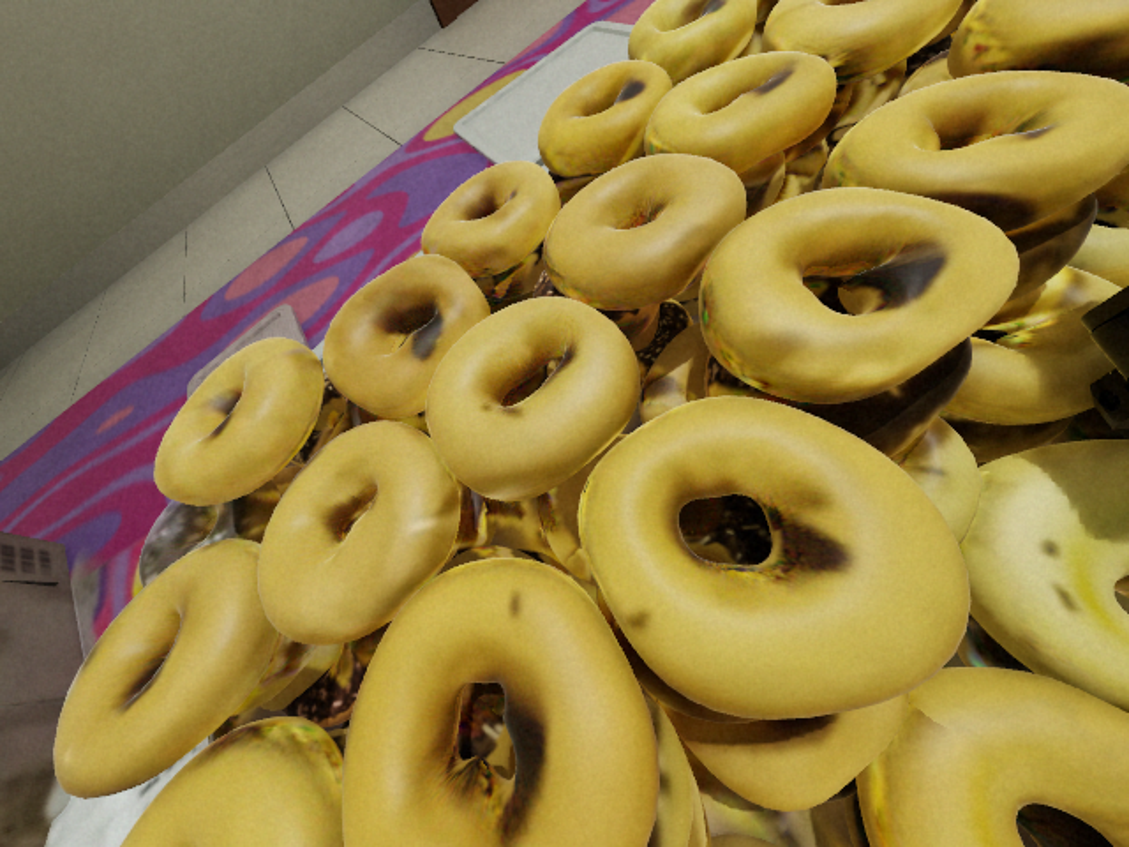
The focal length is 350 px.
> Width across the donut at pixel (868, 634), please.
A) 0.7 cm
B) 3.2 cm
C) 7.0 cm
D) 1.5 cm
C) 7.0 cm
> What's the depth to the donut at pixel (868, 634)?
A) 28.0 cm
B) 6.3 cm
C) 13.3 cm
B) 6.3 cm
